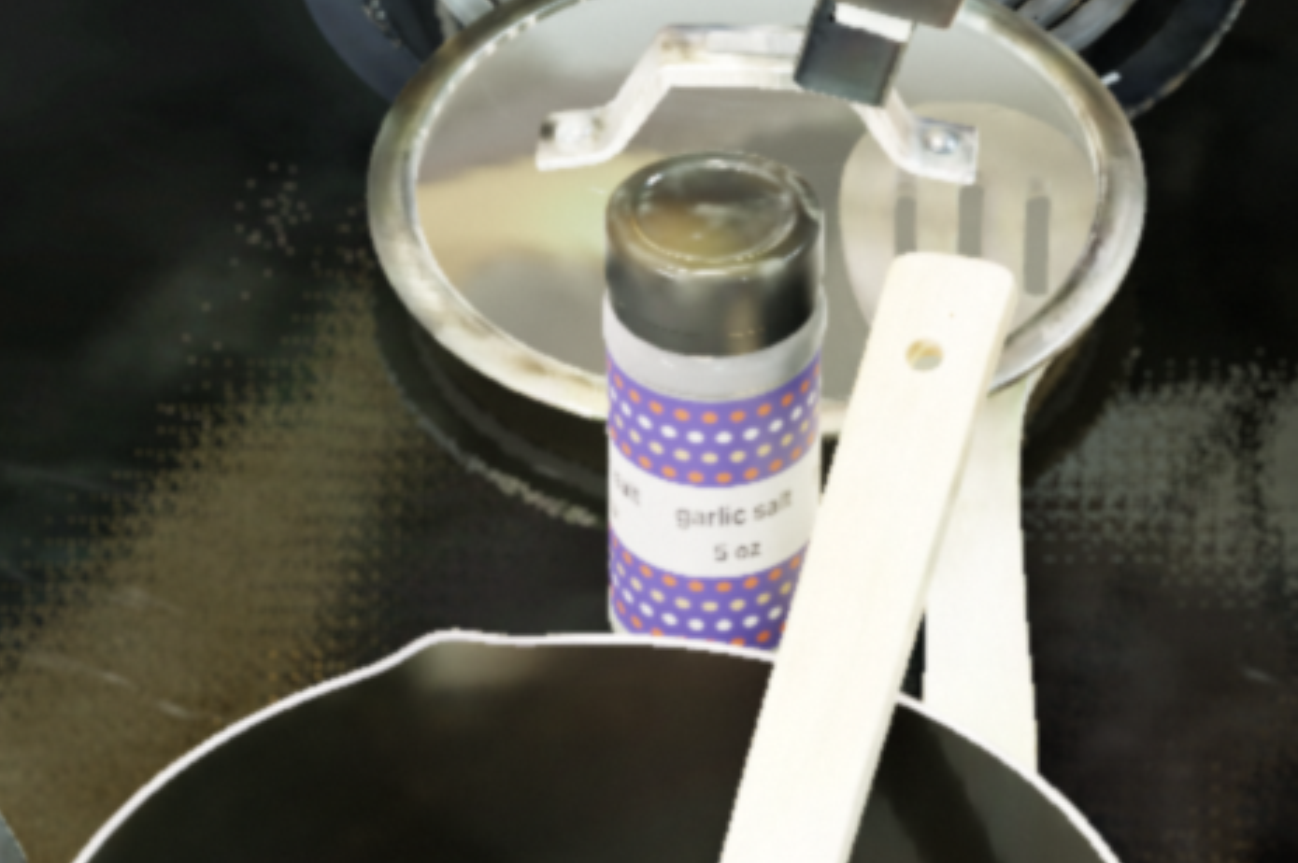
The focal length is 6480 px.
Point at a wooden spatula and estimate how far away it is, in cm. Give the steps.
Location: (876, 612)
Edge pixels: (796, 589), (918, 626)
Apparent size = √((918 − 796)² + (626 − 589)²) = 127 px
Real size ≈ 2.4 cm
Depth = focal length × real size ÷ apparent size = 6480 × 2.4 ÷ 127 = 122.5 cm
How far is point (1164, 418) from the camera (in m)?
1.44
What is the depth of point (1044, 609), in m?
1.39
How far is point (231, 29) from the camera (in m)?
1.56
